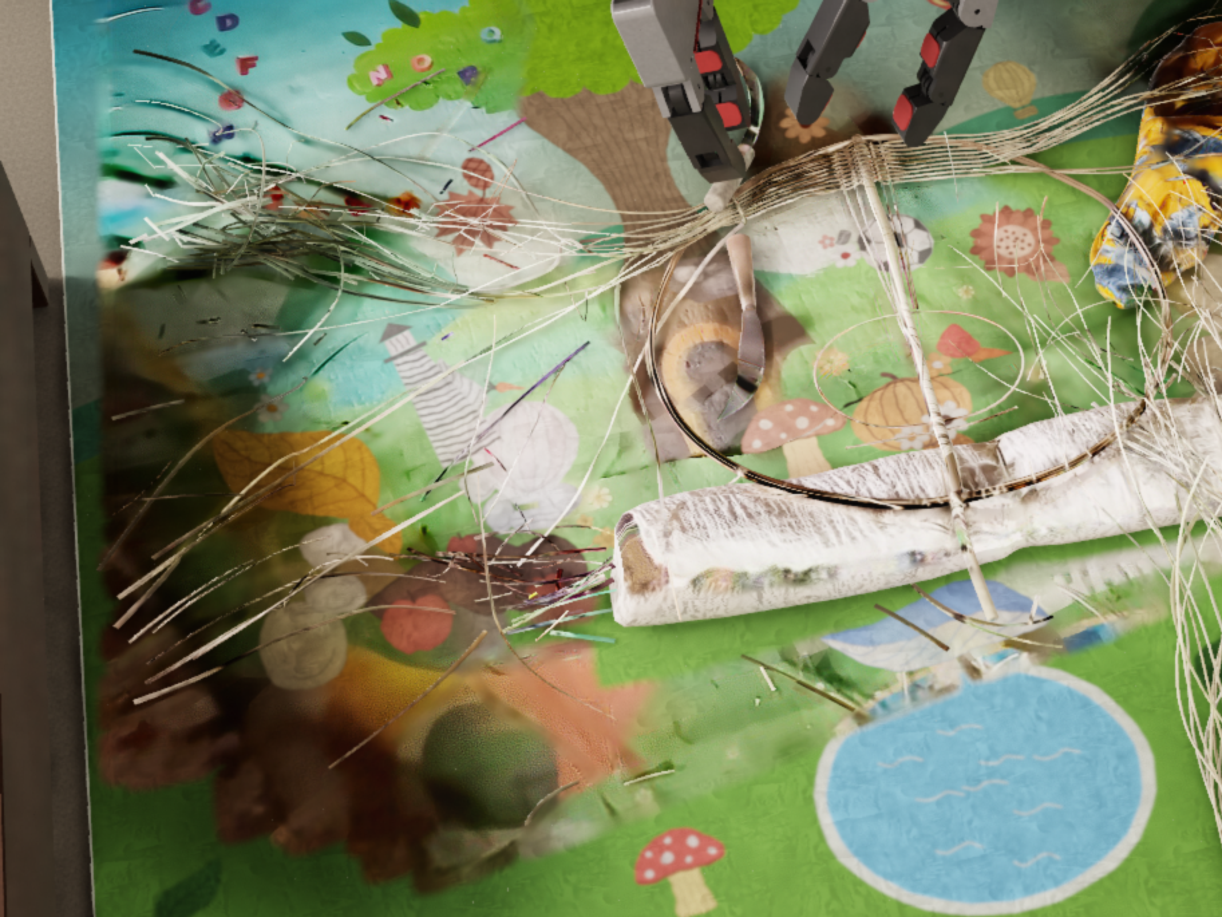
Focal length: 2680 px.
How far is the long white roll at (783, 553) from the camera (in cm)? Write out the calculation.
Real size: about 12.3 cm
Opposite edges: (773, 487), (792, 606)
Apparent size = sqrt((792 - 773)^2 + (606 - 487)^2) = 121 px
Depth = focal length * real size / apparent size = 2680 * 12.3 / 121 = 272.4 cm
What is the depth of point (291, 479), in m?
2.800
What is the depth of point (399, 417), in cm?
283.6
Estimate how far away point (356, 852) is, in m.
2.573
